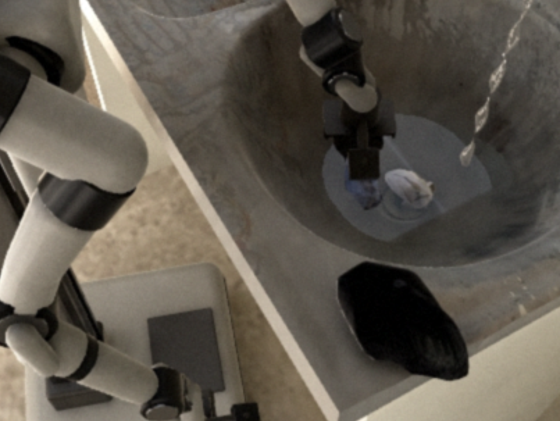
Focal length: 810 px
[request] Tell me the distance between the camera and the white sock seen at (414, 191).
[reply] 1.23 meters.
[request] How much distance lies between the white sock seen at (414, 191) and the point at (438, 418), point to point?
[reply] 0.34 meters.
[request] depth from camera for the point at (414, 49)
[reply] 1.29 meters.
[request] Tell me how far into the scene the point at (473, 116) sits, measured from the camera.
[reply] 1.29 meters.
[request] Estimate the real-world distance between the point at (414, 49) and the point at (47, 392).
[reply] 1.01 meters.
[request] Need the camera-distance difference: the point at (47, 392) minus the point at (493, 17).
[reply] 0.46 meters.
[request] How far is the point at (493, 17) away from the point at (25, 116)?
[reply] 0.74 meters.
